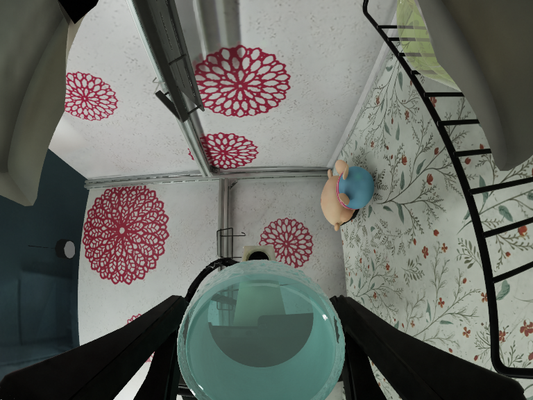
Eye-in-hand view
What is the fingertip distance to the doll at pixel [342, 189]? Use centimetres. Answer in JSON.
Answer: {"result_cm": 43}
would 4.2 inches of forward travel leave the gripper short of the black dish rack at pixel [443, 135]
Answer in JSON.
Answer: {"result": false}
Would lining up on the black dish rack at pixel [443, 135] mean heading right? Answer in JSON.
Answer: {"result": true}
